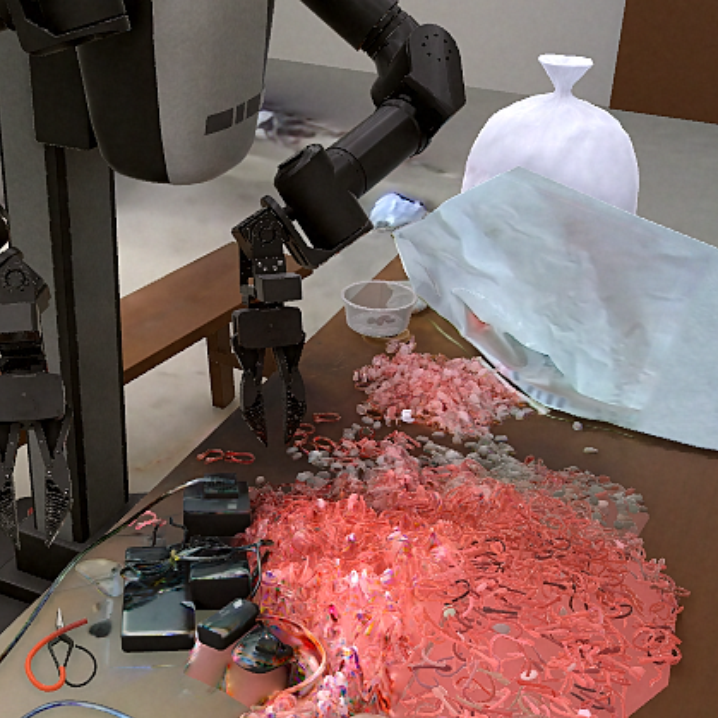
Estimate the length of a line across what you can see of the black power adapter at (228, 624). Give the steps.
True span ≈ 7.1 cm
Opposite edges: (202, 642), (258, 606)
Span in pixels = sqrt((258 - 202)^2 + (642 - 606)^2) = 67 px
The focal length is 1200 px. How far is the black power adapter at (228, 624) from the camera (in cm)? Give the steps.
Distance = focal length * true span / span in pixels = 1200 * 7.1 / 67 = 127.2 cm
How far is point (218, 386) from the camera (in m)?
3.052
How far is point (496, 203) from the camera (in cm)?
182.0
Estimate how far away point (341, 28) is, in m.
1.617
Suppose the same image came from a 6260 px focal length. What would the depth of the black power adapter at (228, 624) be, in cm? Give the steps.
Distance = focal length * true span / span in pixels = 6260 * 7.1 / 67 = 663.4 cm
